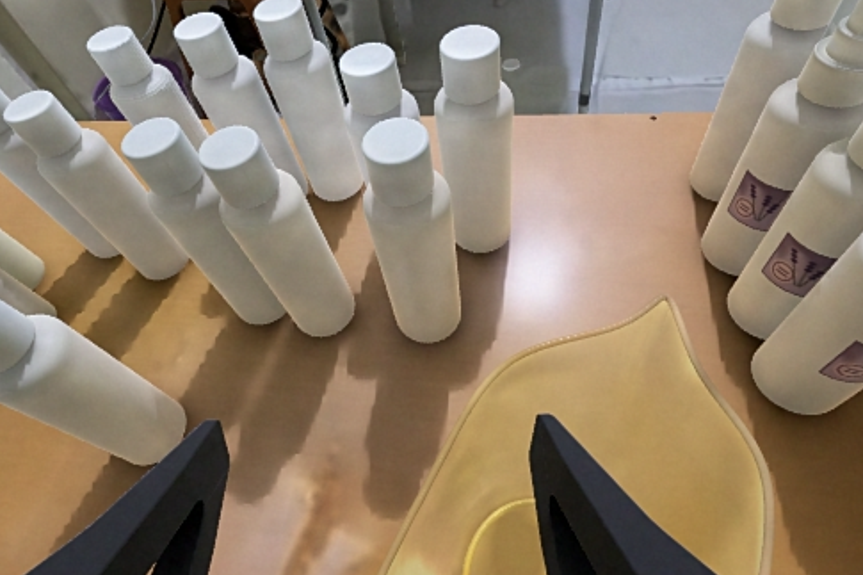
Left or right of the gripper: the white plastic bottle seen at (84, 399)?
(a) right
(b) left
(b)
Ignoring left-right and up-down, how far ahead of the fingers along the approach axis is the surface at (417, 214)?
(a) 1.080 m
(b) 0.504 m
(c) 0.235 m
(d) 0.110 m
(d)
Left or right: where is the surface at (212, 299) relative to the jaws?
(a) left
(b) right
(a)
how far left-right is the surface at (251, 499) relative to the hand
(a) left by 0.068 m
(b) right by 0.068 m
(a)
